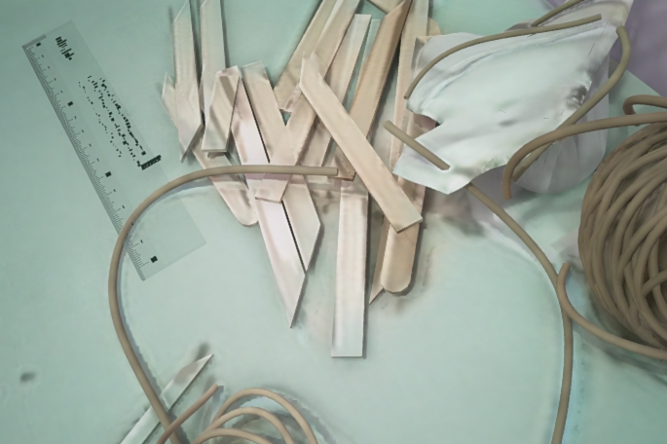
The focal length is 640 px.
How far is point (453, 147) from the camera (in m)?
0.204
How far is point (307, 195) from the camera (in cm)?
23.9
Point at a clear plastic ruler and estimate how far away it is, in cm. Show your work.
Position in the image: (75, 81)
Edges: (69, 140), (126, 111)
Size in the image = sqrt((126 - 69)**2 + (140 - 111)**2) = 64 px
Physical size ~ 2.7 cm
Distance = focal length * physical size / size in the image = 640 * 2.7 / 64 = 27.0 cm
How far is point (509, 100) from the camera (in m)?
0.208
